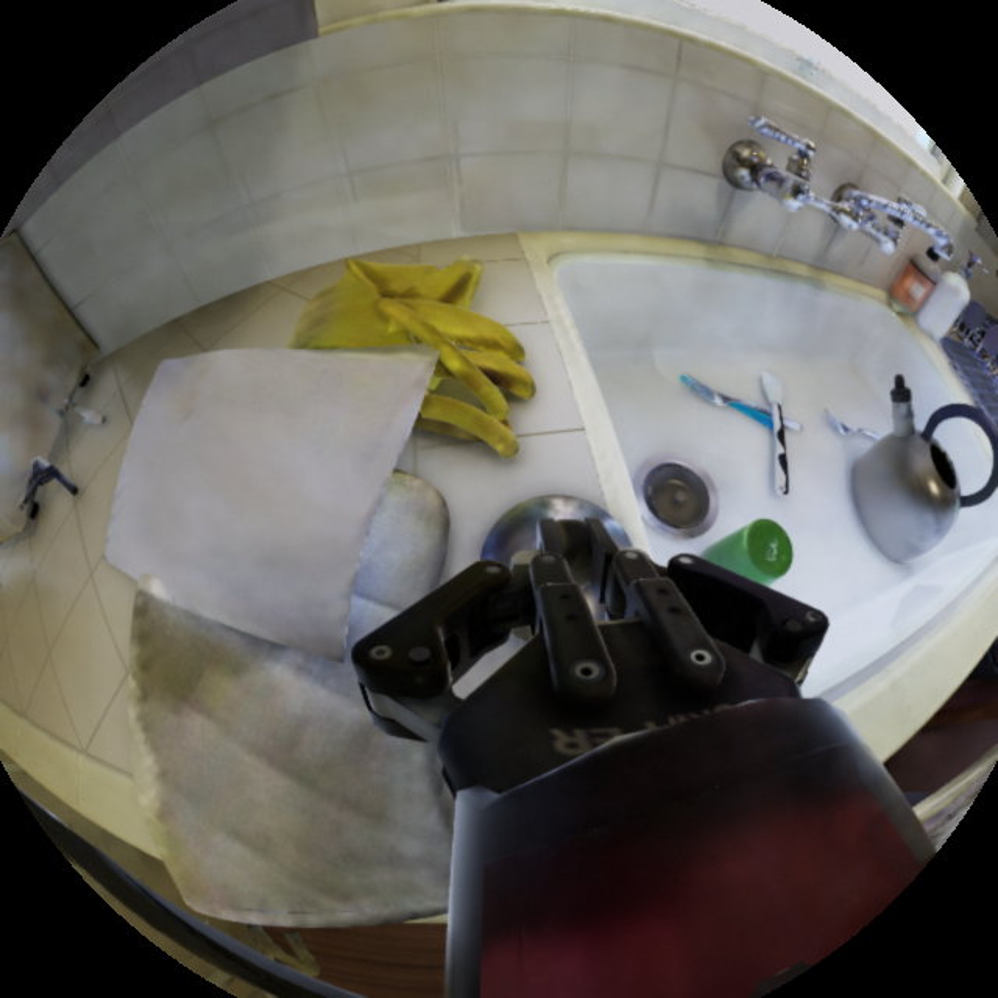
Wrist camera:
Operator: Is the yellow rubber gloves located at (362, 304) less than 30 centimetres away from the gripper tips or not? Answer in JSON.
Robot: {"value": true}
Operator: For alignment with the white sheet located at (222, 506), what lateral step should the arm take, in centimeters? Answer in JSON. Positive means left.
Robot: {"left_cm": 19}
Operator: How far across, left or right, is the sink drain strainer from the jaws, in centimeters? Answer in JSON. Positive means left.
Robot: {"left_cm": -18}
